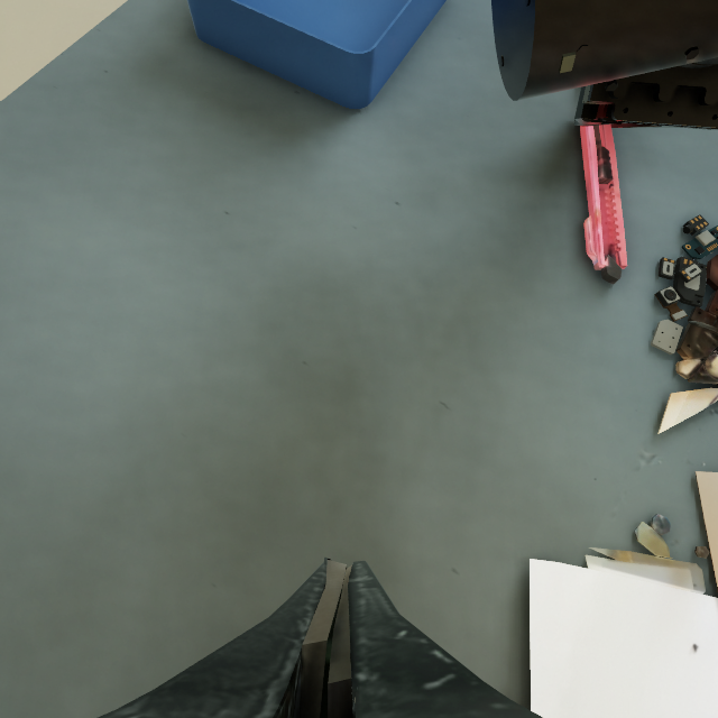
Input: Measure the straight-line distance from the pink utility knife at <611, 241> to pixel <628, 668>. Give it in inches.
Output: 8.3
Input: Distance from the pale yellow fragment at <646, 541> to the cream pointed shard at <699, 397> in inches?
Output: 3.1
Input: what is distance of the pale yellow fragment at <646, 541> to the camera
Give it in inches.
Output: 9.1
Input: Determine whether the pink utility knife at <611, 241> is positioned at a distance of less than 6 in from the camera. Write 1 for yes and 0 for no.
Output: 0
